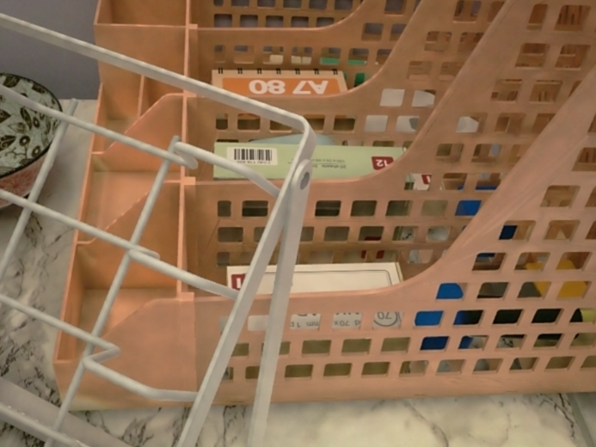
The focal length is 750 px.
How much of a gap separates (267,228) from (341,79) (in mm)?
304

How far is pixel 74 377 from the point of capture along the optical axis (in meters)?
0.279

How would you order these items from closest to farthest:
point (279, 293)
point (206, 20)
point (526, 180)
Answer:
point (279, 293)
point (526, 180)
point (206, 20)

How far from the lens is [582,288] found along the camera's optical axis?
458mm

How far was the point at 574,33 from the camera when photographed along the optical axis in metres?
0.358

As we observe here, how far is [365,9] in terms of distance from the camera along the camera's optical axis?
51.8 centimetres

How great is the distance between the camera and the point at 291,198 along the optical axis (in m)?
0.255

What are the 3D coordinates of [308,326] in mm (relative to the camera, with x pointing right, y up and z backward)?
(6, -55, -402)

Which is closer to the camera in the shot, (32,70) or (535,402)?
(535,402)

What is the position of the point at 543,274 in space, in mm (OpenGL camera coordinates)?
(117, -24, -357)

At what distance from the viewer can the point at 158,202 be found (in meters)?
0.411

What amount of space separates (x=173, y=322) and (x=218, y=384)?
4.10 inches

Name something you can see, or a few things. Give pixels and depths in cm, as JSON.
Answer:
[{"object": "orange plastic file organizer", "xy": [553, 76], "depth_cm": 37.5}, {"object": "white wire dish rack", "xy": [72, 428], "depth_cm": 39.2}]

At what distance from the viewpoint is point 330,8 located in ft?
1.980

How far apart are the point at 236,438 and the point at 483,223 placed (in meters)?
0.174

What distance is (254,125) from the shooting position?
1.626 feet

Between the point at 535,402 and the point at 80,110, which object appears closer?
the point at 535,402

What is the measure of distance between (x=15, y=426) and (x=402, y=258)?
235mm
